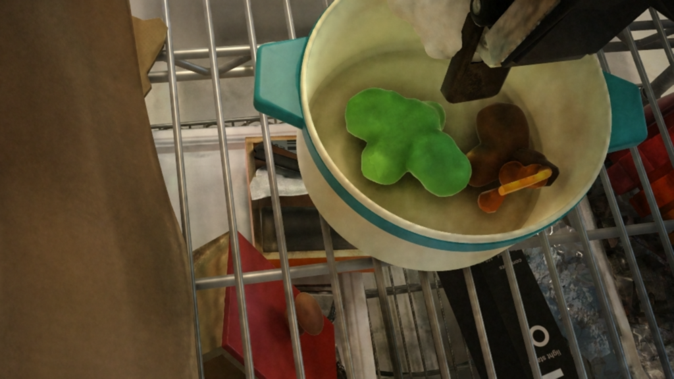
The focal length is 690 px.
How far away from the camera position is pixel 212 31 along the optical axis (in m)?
0.34

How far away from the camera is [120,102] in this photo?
0.956 feet

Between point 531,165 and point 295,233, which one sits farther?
point 295,233

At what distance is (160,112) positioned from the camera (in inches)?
43.47

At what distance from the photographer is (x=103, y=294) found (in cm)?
22.4

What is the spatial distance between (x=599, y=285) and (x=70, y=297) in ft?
0.74

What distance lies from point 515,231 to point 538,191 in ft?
0.25

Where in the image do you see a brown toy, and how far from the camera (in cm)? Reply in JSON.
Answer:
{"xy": [501, 158], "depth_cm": 30.6}

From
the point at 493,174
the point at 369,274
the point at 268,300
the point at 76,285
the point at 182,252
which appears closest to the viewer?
the point at 76,285

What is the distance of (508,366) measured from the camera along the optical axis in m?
0.80

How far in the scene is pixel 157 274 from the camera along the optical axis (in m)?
0.26

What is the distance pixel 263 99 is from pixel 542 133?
0.460ft

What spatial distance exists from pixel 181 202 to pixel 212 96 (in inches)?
33.63

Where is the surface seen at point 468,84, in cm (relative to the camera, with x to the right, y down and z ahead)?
(4.5, -3.6, 23.6)

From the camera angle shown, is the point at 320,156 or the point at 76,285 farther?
the point at 320,156

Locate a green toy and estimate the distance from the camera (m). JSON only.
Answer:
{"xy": [370, 119], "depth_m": 0.296}

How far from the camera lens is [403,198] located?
0.31m

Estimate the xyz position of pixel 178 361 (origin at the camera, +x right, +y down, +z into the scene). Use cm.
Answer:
(-5.9, 6.4, 25.7)

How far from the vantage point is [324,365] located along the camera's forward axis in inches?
19.51
